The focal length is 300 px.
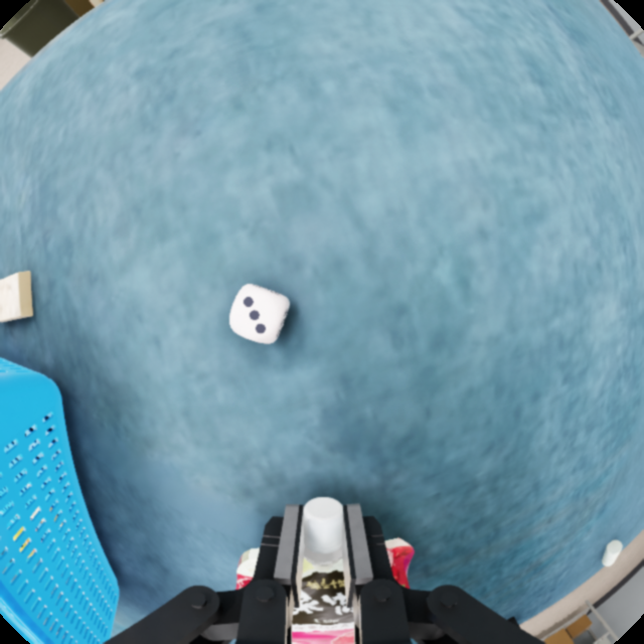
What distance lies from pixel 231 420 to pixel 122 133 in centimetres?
15.3

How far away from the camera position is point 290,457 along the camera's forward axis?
12.3cm

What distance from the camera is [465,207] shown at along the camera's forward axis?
0.11m

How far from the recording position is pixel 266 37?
0.10 meters

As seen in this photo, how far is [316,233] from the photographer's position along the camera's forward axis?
0.373ft

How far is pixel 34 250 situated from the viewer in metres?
0.11

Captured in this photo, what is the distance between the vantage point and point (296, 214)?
11.3 cm

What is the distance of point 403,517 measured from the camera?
127mm

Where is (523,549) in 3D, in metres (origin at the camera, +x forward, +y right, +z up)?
(0.133, 0.142, -0.161)

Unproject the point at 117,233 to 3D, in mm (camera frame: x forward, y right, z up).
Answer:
(113, -95, 41)

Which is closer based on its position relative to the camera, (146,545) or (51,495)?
(51,495)

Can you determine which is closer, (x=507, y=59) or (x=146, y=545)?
(x=507, y=59)

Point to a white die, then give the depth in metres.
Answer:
(262, 324), 0.099 metres

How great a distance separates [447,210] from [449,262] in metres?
0.02

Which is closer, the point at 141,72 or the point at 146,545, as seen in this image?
the point at 141,72

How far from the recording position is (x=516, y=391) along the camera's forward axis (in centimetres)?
12.1

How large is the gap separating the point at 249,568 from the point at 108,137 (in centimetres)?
21.8

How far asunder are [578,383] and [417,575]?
5.84 inches
